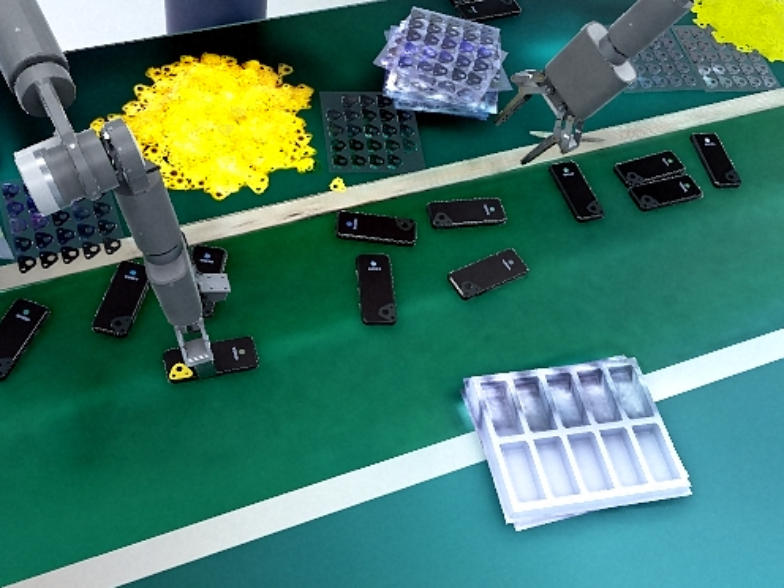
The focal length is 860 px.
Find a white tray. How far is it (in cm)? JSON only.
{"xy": [593, 414], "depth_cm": 107.4}
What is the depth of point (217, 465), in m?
1.006
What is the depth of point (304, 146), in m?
1.296
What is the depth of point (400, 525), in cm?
98.8
